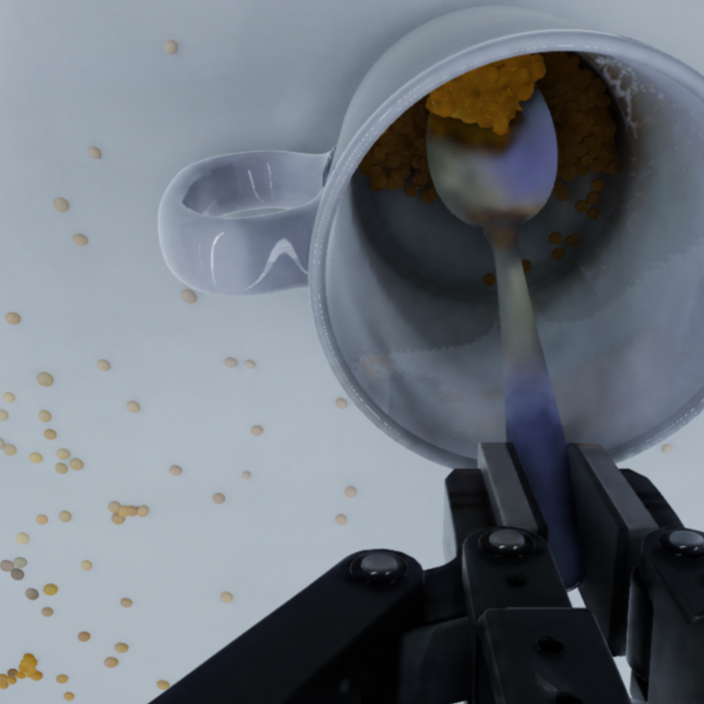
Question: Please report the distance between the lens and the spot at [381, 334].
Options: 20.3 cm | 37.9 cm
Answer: 20.3 cm

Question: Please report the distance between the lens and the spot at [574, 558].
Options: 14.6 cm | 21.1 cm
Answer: 14.6 cm

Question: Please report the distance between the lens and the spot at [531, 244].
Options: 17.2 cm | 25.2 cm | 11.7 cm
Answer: 25.2 cm

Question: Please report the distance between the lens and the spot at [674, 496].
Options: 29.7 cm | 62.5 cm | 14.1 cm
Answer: 29.7 cm

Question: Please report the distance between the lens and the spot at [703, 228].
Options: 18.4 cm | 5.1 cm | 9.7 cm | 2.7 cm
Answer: 18.4 cm

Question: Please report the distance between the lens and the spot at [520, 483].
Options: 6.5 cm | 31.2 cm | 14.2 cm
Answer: 14.2 cm

